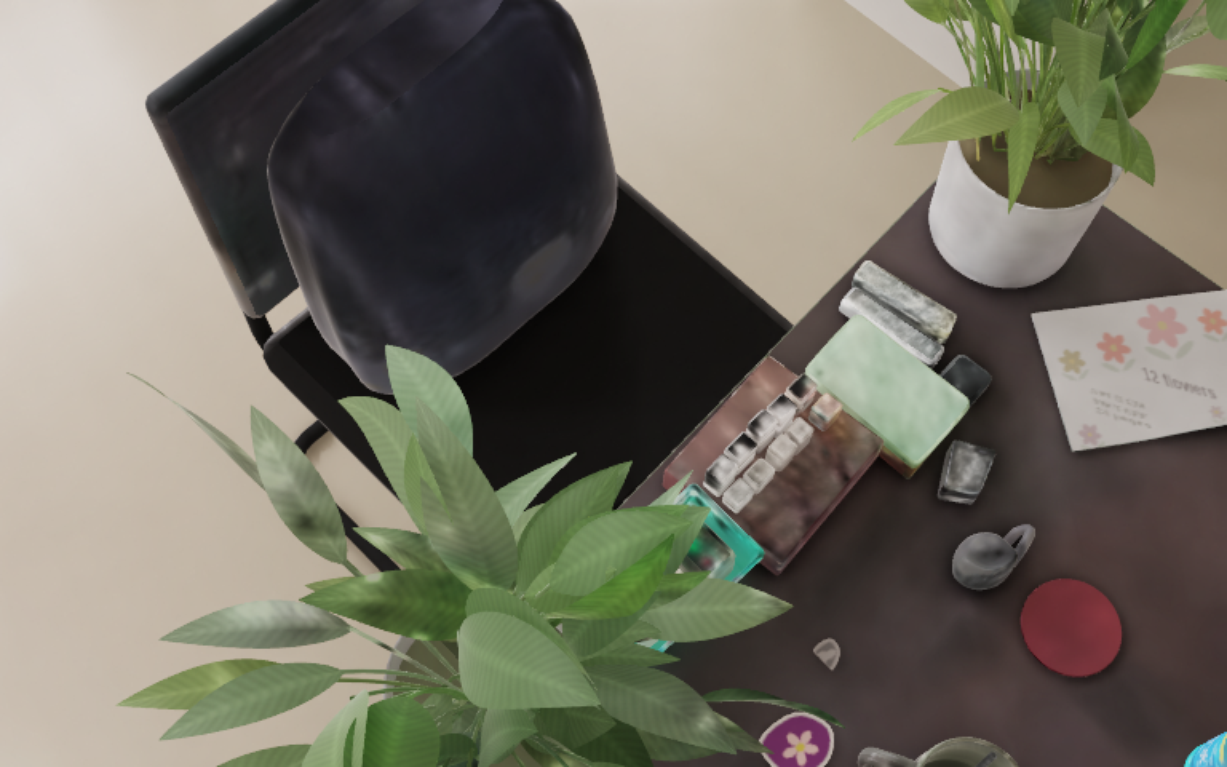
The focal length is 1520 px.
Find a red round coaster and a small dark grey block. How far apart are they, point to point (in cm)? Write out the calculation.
Red round coaster: pixel (1082, 641), depth ≈ 136.9 cm
Small dark grey block: pixel (972, 460), depth ≈ 141.0 cm
Difference across the image ≈ 18.3 cm
Depth difference = 141.0 - 136.9 = 4.1 cm
Total distance = √(difference across the image² + depth difference²) = √(18.3² + 4.1²) = 18.8 cm
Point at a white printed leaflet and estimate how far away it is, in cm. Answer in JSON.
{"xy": [1125, 385], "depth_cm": 147.8}
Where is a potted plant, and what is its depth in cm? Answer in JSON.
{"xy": [1047, 123], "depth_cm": 138.8}
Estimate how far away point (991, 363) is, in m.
1.49
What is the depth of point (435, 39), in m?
1.49
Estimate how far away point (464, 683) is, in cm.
92.2
